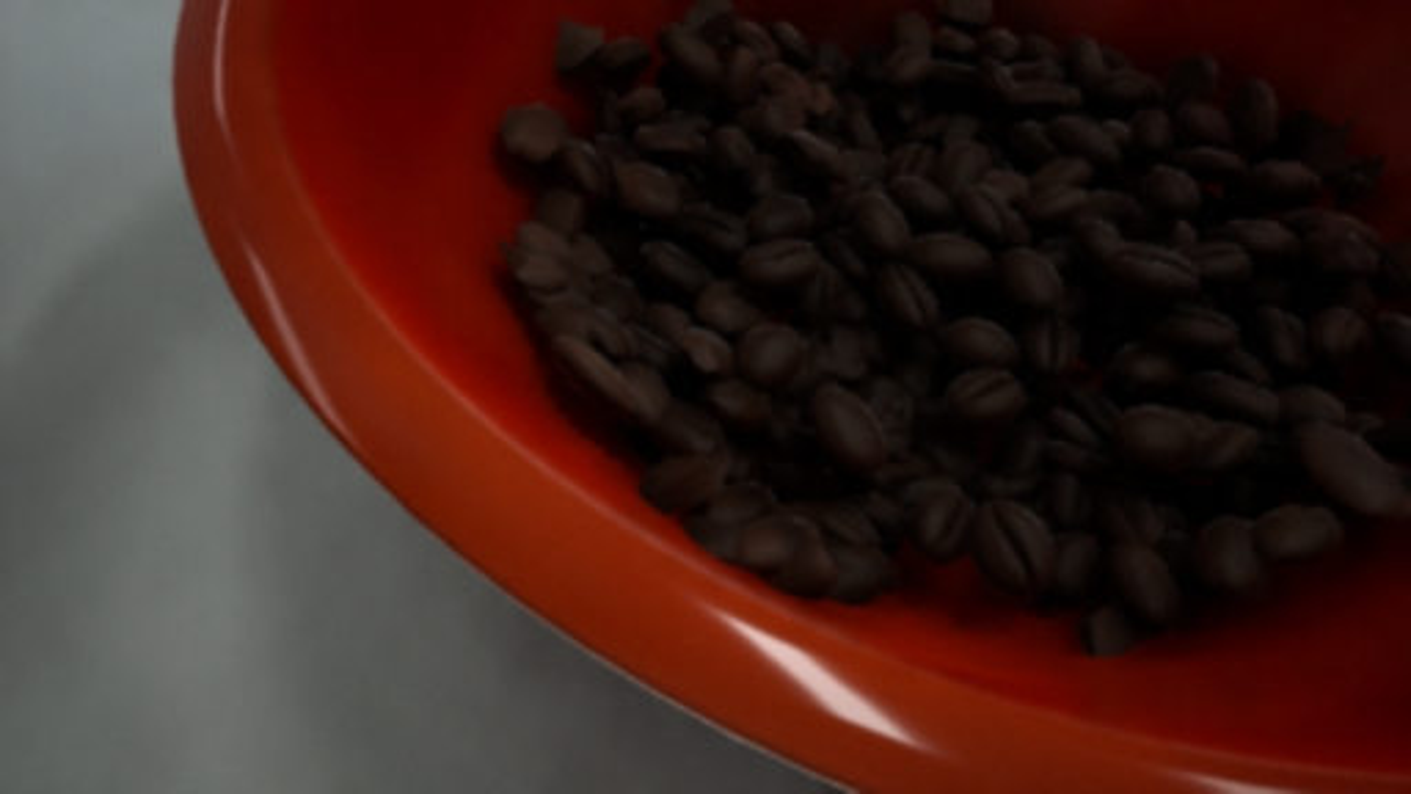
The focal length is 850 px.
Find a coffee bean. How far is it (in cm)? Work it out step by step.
Pixel: (1084, 144)
Opposite edges: (1047, 125), (1120, 165)
Span in pixels = √((1120 − 1047)² + (165 − 125)²) = 83 px
Real span ≈ 1.2 cm
Distance from the camera = focal length × real span ÷ span in pixels = 850 × 1.2 ÷ 83 = 12.3 cm
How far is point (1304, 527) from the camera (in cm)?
8.7
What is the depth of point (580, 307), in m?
0.097
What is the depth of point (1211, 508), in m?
0.101
